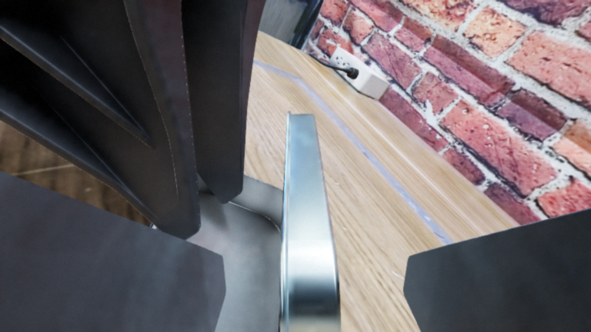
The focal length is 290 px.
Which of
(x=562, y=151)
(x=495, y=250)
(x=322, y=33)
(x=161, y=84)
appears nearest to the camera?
(x=495, y=250)

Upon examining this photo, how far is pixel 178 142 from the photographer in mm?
82

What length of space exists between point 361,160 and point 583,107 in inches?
13.63

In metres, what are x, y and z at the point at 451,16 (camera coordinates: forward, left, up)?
(0.554, -0.295, 0.283)

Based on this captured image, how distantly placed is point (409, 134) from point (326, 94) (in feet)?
0.63

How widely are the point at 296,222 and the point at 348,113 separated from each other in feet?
1.29

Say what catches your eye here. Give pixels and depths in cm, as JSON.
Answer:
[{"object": "white power strip", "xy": [362, 84], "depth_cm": 60.1}]

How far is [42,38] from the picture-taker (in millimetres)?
75

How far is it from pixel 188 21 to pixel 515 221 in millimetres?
520

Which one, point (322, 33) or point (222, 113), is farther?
point (322, 33)

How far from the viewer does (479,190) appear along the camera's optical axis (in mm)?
482

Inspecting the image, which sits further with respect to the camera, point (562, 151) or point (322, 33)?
point (322, 33)

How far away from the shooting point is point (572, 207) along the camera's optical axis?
40.2cm

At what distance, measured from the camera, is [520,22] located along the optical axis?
19.04 inches

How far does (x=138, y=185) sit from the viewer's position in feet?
0.31

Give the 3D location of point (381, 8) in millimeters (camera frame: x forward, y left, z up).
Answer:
(684, -201, 368)

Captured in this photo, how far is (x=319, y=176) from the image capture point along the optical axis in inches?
3.15

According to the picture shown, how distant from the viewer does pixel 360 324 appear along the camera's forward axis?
5.46 inches
